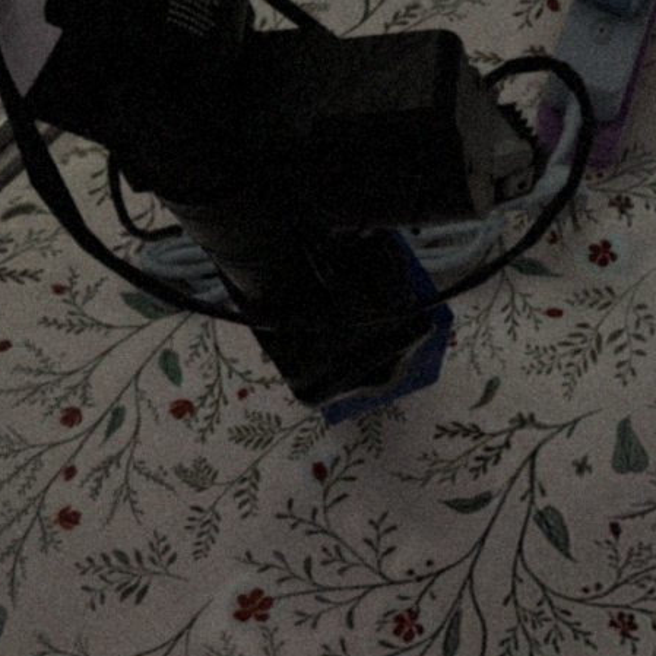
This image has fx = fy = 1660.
From where this photo was taken, how far away is the spot at (358, 129), in centimeters? -> The spot at (358, 129) appears at a camera distance of 58.7 cm.
Camera-wise, the spot at (167, 171) or the spot at (590, 27), which is closer? -> In the depth comparison of the spot at (167, 171) and the spot at (590, 27), the closer one is the spot at (167, 171).
What depth does the camera see the spot at (273, 178) at, in centimeters? -> The spot at (273, 178) lies at roughly 61.8 cm from the camera.
Could you estimate how far the spot at (227, 228) is from the camera, in centimeters? -> The spot at (227, 228) has a depth from the camera of 62.9 cm.
Any idea how far the spot at (396, 249) is from the spot at (358, 129), in centimeters? -> The real-world distance between the spot at (396, 249) and the spot at (358, 129) is approximately 7.6 cm.
In this photo, does the spot at (396, 249) lie less than 40 cm from the point the shot was taken from? Answer yes or no. -> no
What depth does the camera see the spot at (234, 57) at, in centimeters? -> The camera sees the spot at (234, 57) at a depth of 57.3 cm.
